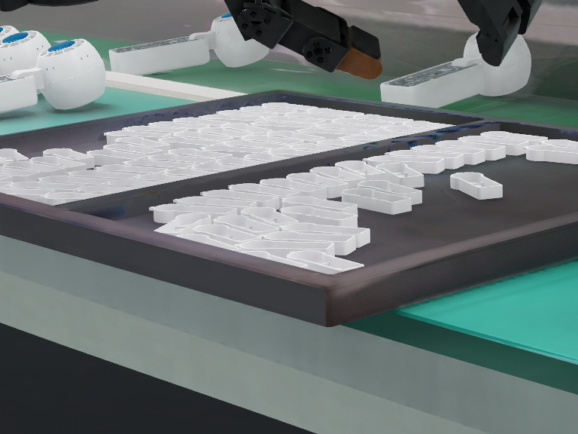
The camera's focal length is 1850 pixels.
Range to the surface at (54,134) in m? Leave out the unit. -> 1.44
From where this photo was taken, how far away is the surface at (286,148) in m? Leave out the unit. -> 1.36
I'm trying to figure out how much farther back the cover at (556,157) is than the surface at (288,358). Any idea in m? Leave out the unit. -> 0.22
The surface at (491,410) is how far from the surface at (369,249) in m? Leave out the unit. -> 0.16
